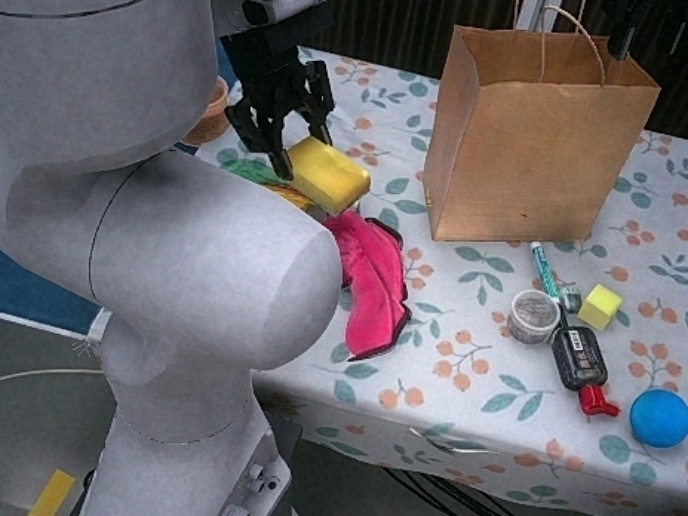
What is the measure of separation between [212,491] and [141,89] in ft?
1.305

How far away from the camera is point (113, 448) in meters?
0.616

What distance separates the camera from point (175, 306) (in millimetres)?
402

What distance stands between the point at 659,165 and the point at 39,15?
97.7 cm

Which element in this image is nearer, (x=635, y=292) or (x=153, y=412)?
(x=153, y=412)

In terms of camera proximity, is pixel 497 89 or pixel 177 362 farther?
pixel 497 89

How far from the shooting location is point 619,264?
3.029 ft

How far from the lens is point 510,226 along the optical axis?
0.916 m

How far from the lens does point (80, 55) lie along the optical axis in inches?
11.42

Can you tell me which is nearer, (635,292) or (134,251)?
(134,251)

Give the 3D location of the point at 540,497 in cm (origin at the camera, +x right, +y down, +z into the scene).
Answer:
(23.2, 28.4, 82.6)

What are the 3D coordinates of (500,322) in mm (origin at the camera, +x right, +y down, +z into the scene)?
(190, 78, 853)

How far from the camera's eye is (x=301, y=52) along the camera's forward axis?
116.9 cm

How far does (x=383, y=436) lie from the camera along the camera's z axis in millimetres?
805

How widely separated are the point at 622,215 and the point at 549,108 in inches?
11.51

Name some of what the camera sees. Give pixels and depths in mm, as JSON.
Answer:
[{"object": "brown paper bag", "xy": [571, 117], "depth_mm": 776}, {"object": "yellow cube", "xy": [593, 310], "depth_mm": 839}, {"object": "pink cloth", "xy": [372, 304], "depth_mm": 832}, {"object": "yellow sponge", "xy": [307, 159], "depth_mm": 832}, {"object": "blue ball", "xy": [656, 415], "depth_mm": 720}]

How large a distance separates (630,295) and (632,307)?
0.062 ft

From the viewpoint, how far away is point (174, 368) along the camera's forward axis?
0.458 metres
